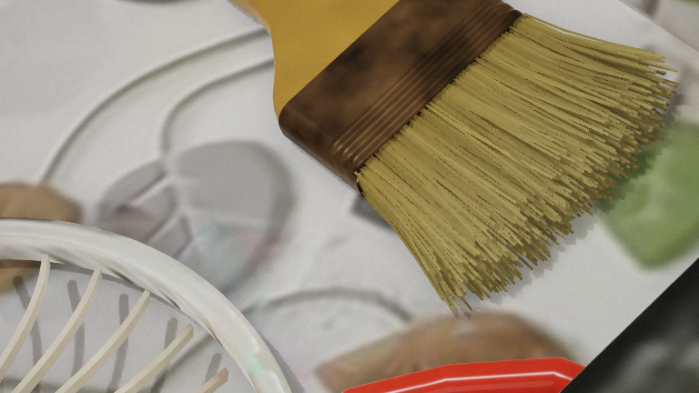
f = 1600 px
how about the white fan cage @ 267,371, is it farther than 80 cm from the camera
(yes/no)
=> no
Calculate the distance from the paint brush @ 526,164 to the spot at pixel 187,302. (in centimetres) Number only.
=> 8.5
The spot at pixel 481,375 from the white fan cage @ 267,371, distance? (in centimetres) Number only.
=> 4.7
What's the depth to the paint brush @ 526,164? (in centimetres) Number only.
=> 36.6
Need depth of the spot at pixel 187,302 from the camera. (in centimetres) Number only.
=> 37.2
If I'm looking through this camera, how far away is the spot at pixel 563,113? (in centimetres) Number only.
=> 37.6
